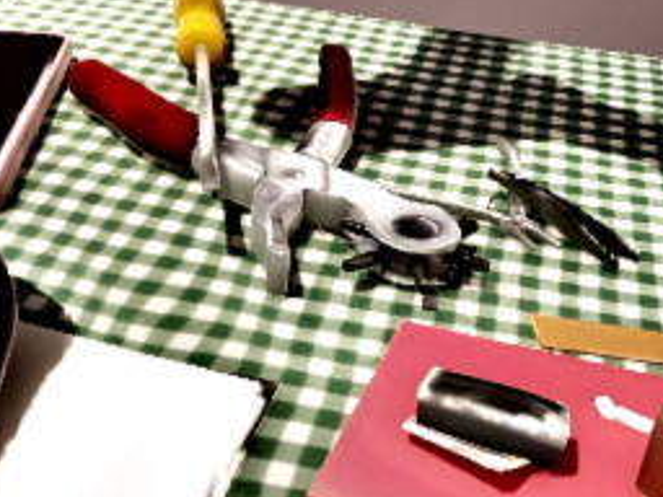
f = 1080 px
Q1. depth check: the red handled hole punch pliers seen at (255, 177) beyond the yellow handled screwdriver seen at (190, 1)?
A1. No

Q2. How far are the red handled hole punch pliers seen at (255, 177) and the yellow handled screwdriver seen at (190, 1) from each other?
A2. Roughly 18.5 centimeters

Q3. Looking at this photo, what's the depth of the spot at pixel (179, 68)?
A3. Roughly 55.9 centimeters

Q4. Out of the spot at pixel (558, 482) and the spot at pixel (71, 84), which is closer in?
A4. The spot at pixel (558, 482)

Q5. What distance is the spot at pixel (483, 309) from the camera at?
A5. Roughly 38.3 centimeters

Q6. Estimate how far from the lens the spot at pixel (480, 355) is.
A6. Roughly 34.8 centimeters

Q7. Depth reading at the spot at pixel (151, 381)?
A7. Roughly 32.9 centimeters

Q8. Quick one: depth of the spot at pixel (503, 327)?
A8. Roughly 37.4 centimeters

